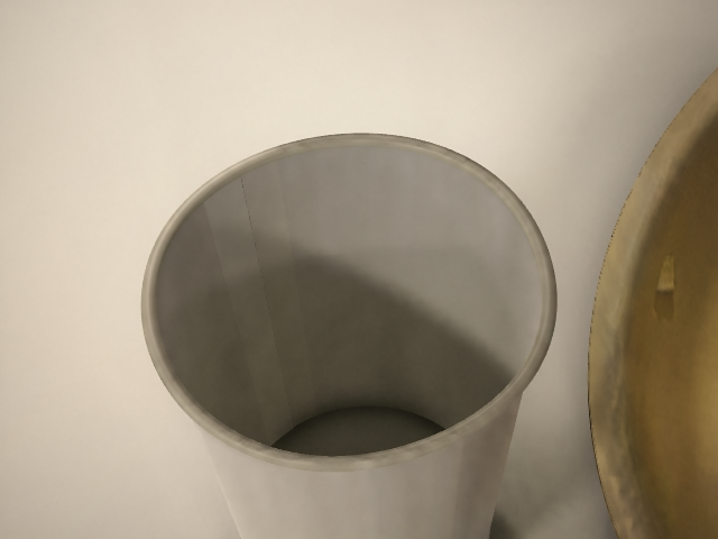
From the viewpoint of this photo, the spot at (x=134, y=93) is 25.5 inches away.
The estimated depth of the white cup seen at (x=386, y=327) from the camera is 22.2 inches.
The nearer to the camera, of the spot at (x=440, y=439) and the spot at (x=259, y=38), is the spot at (x=440, y=439).
Given the spot at (x=86, y=52) and the spot at (x=210, y=206), the farther one from the lens is the spot at (x=86, y=52).
As far as I can tell, the spot at (x=371, y=274) is 21.7 inches from the camera.
Between the spot at (x=86, y=52) and the white cup seen at (x=386, y=327), the distance is 5.3 inches.
As far as I can tell, the spot at (x=366, y=226) is 21.3 inches from the camera.
Taking depth into account, the spot at (x=210, y=206) and the spot at (x=134, y=93) are 5.3 inches apart.
